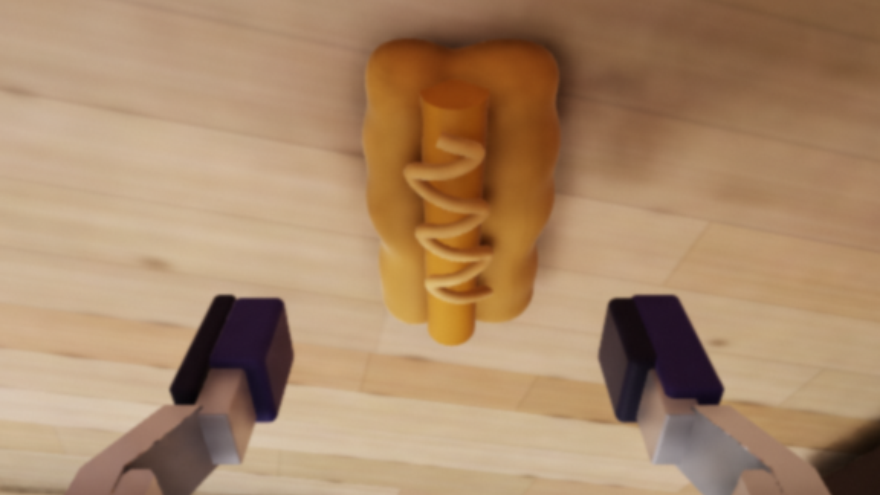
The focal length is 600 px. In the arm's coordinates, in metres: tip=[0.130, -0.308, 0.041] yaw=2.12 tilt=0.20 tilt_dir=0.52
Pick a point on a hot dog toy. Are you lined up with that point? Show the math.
Hot dog toy: at (427, 205)
Going straight down, the gripper lands at: (446, 263)
Offset right in the image ≈ -0.005 m
Offset up in the image ≈ 0.018 m
Image right, in the arm's axes = (cos(yaw), sin(yaw)) = (cos(2.12), sin(2.12)) = (-0.522, 0.853)
Image up, in the arm's axes = (-sin(yaw), cos(yaw)) = (-0.853, -0.522)
Move = offset right * image right + offset up * image up = -0.005 * (-0.522, 0.853) + 0.018 * (-0.853, -0.522) = (-0.013, -0.014) m
New position = tip + move = (0.130, -0.308) + (-0.013, -0.014) = (0.117, -0.322) m
Distance to move = sqrt((-0.013)^2 + (-0.014)^2) = 0.019 m
Lined up (within 0.02 m)? 0.019 < 0.02, so yes
